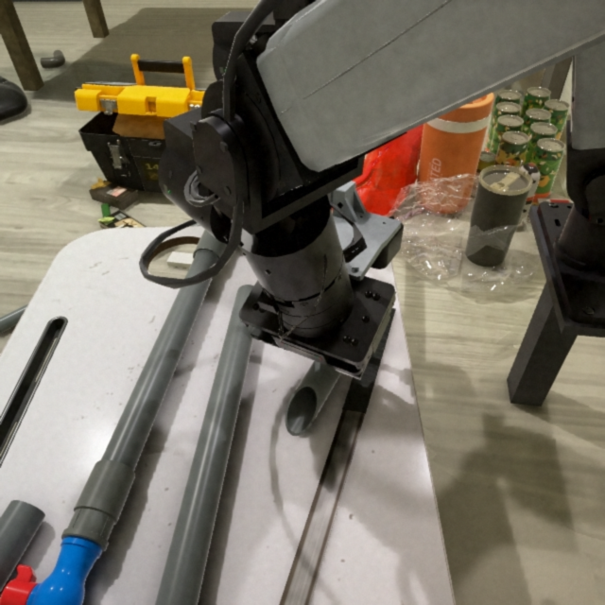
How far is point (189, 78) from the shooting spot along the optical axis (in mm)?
1025

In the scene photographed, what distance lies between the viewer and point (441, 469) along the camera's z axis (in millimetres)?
661

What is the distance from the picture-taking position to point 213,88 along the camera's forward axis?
0.732 ft

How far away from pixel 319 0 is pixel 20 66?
1.77 meters

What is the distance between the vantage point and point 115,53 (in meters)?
1.86

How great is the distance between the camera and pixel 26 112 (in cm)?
151.5

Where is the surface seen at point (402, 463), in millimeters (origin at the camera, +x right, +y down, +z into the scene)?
(79, 127, 402)

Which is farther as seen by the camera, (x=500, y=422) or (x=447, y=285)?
(x=447, y=285)

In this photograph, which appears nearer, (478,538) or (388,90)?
(388,90)

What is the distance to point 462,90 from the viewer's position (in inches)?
5.89

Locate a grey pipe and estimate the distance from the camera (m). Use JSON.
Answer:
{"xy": [307, 400], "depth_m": 0.444}

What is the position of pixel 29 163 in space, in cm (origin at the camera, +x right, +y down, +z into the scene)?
(-69.0, -35.3, 128.9)

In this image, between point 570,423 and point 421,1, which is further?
point 570,423

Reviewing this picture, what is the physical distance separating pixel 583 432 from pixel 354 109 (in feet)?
2.21

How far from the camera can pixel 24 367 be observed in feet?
1.59

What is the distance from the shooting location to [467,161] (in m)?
0.97

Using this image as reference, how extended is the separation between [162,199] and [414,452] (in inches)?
35.83

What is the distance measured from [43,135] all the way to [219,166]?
4.622 feet
